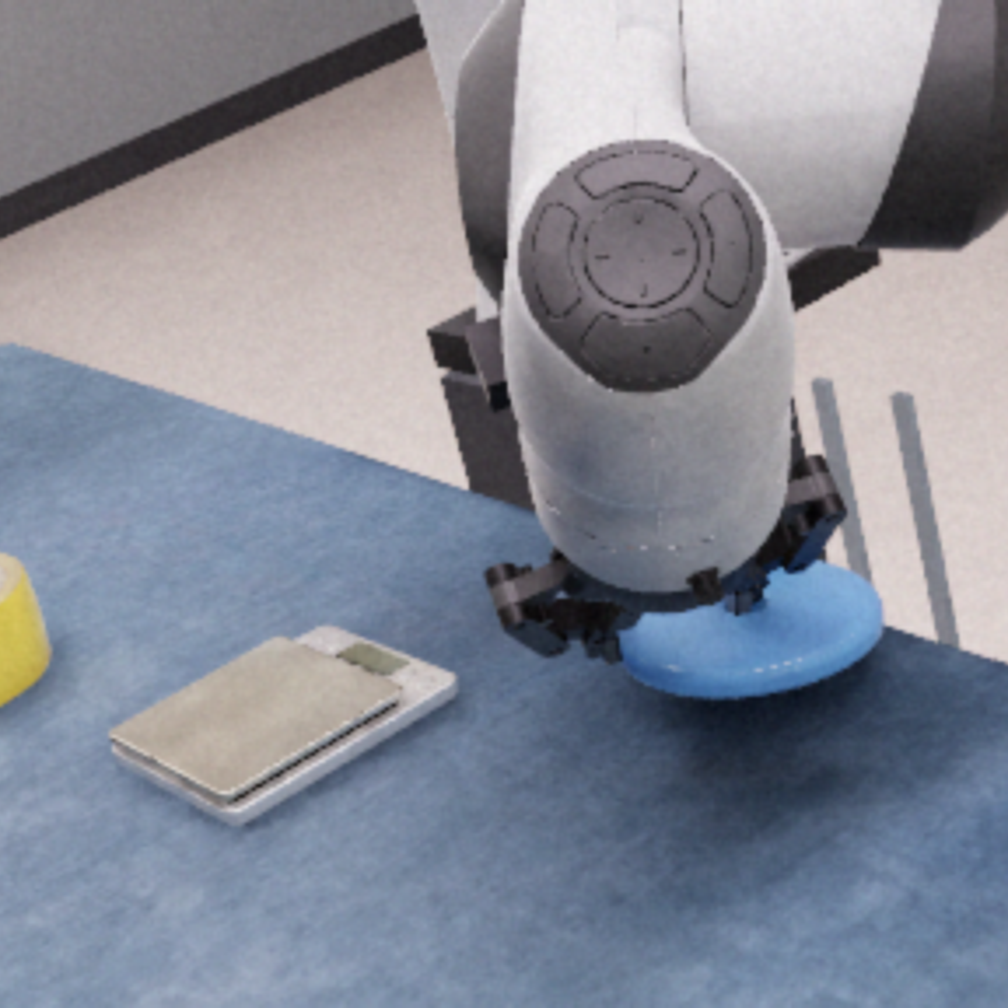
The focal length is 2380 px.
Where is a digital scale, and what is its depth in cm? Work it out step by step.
Pixel: (292, 687)
Edge pixels: (158, 787), (398, 651)
Size in pixels = √((398 - 158)² + (787 - 651)²) = 276 px
Actual size ≈ 12.8 cm
Depth = focal length × actual size / size in pixels = 2380 × 12.8 / 276 = 110.4 cm
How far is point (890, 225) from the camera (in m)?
0.731
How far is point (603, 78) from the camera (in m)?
0.706
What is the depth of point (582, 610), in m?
0.939
